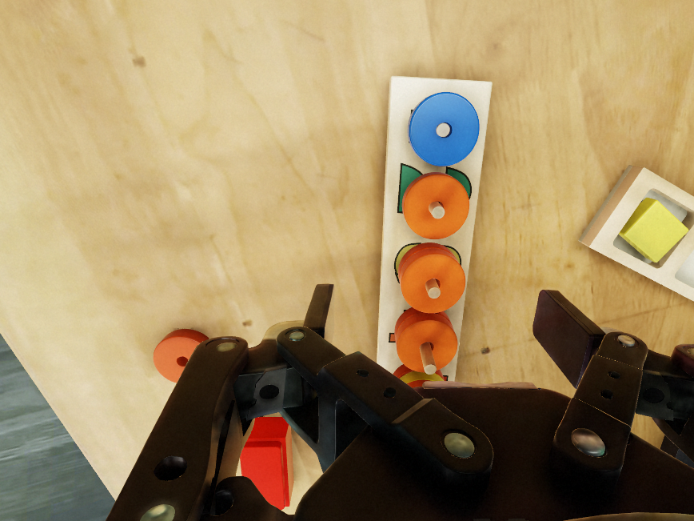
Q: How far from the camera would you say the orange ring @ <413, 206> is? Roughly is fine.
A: 20 centimetres
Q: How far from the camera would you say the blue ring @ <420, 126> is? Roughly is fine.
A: 19 centimetres
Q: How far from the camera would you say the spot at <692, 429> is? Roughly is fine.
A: 10 centimetres
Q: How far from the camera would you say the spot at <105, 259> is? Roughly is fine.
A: 25 centimetres
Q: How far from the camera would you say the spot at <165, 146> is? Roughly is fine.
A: 22 centimetres
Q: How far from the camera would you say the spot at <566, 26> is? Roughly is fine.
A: 19 centimetres
